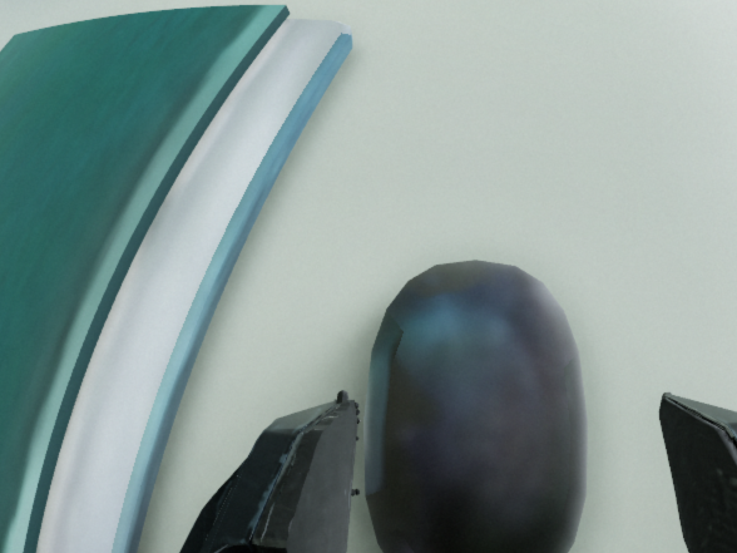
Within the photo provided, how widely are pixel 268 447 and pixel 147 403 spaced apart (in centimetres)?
9.7

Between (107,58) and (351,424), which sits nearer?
(351,424)

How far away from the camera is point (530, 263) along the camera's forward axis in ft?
0.55

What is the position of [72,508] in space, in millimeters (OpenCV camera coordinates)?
(-106, 74, 140)

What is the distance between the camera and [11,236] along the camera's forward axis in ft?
0.63

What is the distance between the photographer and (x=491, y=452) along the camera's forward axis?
0.11 meters

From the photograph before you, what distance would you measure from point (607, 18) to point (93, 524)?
0.33 m

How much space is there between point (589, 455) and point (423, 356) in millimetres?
65

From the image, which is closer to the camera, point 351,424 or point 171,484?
point 351,424

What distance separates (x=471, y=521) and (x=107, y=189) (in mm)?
183

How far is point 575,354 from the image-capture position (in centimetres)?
13.1

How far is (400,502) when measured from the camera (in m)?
0.11

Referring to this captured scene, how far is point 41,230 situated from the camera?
18.7 centimetres

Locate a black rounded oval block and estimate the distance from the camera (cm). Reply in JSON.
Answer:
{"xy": [478, 498], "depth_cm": 10.4}

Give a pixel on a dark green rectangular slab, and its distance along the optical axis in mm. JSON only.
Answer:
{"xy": [4, 378], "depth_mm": 159}

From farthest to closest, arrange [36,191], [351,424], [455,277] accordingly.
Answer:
[36,191] > [455,277] > [351,424]

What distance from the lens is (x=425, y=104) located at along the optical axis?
0.21 meters

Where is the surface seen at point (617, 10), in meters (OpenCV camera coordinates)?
(0.130, -0.155, 0.230)

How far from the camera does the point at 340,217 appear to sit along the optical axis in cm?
18.8
